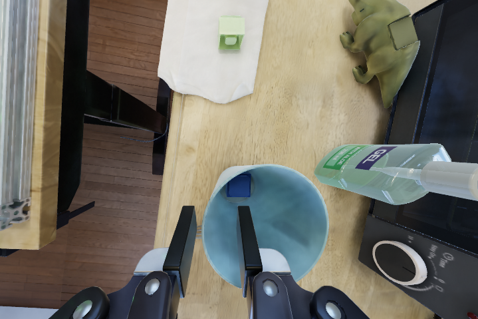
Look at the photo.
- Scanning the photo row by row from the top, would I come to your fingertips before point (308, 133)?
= nope
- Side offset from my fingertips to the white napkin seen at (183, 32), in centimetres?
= left: 4.8
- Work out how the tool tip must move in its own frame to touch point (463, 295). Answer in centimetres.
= right: 22.8, down: 10.1 and forward: 0.5
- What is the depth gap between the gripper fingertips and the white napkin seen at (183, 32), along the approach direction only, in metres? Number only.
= 0.183
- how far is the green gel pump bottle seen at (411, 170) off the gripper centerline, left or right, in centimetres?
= right: 17.1
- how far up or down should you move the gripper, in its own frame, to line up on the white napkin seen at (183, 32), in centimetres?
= up: 14.3
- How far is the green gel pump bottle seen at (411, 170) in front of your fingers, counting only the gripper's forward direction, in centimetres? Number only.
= 4.6
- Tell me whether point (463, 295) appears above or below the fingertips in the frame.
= below
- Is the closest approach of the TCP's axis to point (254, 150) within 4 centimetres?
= nope
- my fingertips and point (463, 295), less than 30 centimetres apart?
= yep
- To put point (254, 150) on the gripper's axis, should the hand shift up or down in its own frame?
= down
